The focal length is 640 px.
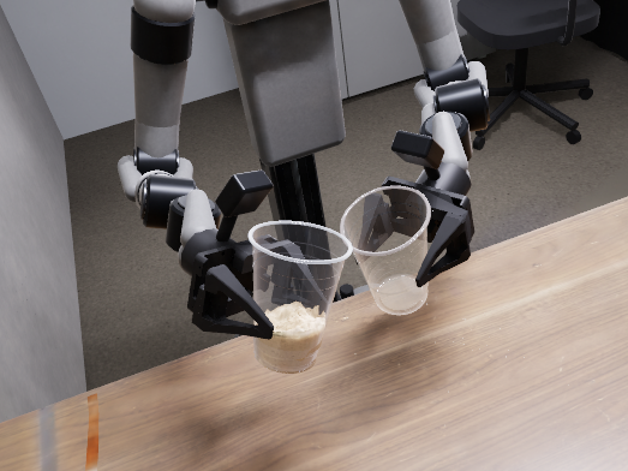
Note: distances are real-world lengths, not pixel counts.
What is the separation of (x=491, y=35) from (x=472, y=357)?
6.207ft

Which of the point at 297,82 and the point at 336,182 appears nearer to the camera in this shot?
the point at 297,82

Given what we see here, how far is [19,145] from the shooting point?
222.0cm

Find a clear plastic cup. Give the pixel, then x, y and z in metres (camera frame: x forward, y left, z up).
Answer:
[371,249], at (0.721, -0.064, -0.016)

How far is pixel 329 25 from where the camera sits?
3.497 feet

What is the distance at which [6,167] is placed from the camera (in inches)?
76.31

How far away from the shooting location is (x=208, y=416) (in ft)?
2.526

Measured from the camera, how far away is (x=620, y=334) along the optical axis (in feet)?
2.568

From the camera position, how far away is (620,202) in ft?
3.176

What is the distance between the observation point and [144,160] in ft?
3.226

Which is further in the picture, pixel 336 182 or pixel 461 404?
pixel 336 182

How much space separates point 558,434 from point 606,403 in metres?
0.070

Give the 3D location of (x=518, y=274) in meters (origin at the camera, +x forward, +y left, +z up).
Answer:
(0.883, -0.278, -0.053)

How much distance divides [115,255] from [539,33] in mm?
1780

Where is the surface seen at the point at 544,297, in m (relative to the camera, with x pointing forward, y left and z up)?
(0.844, -0.300, -0.081)

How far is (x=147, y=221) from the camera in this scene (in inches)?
29.15

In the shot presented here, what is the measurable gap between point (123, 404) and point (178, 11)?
0.521 m

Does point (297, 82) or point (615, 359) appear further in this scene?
point (297, 82)
